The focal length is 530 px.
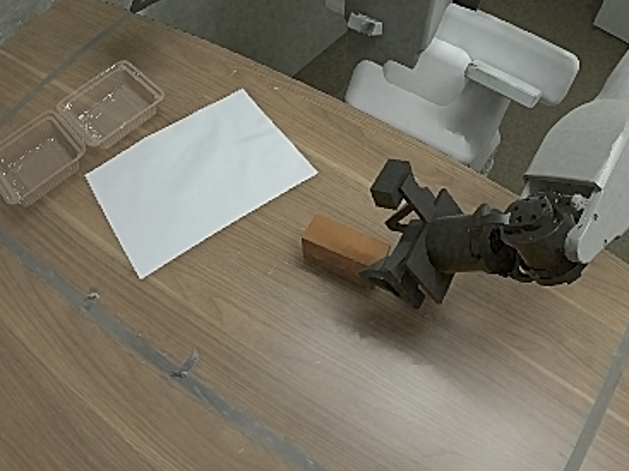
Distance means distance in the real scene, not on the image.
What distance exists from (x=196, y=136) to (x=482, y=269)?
1.611 feet

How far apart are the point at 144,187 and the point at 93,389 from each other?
291 millimetres

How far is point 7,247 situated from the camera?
0.695 metres

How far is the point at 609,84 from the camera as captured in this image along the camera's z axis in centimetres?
47.0

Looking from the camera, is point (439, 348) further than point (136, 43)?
No

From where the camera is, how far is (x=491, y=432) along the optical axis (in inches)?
21.50

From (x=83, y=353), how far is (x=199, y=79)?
47.8cm

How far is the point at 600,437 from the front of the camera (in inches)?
21.00

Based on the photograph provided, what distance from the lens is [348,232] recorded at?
2.050ft

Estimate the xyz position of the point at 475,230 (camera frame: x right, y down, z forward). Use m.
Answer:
(0.141, -0.006, 0.451)

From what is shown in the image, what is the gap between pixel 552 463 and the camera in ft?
1.713

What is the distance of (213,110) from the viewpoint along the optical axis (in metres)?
0.807

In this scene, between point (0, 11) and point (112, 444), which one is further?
point (0, 11)

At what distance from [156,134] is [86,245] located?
20.2 centimetres

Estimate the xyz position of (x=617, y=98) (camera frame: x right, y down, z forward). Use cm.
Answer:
(28.8, -14.3, 44.4)

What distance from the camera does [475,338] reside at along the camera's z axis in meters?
0.607

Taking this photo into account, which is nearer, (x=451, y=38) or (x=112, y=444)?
(x=112, y=444)

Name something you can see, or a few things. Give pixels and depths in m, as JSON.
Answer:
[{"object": "brown block", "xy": [335, 247], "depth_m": 0.614}, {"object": "white paper", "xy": [199, 165], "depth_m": 0.747}, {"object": "clear clamshell container", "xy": [50, 156], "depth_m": 0.774}]
